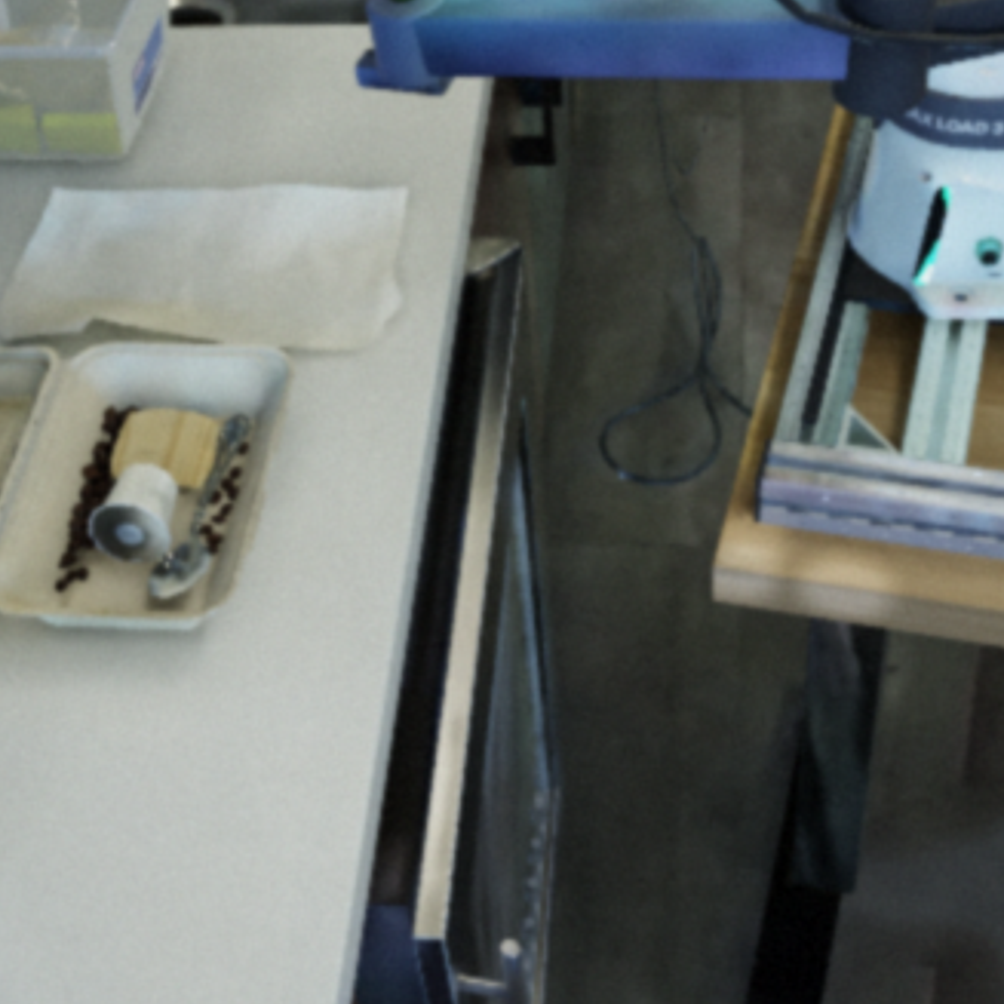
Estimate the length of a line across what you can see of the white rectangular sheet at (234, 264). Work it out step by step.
True size: about 27.8 cm
Opposite edges: (21, 258), (392, 269)
Apparent size = sqrt((392 - 21)^2 + (269 - 258)^2) = 371 px
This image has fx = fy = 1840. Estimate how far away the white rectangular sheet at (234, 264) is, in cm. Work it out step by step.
Depth = focal length * true size / apparent size = 1840 * 27.8 / 371 = 137.9 cm
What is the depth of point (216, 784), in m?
1.033
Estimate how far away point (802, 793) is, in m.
1.693
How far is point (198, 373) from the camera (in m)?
1.224
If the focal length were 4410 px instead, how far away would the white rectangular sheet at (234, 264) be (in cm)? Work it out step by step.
Depth = focal length * true size / apparent size = 4410 * 27.8 / 371 = 330.5 cm
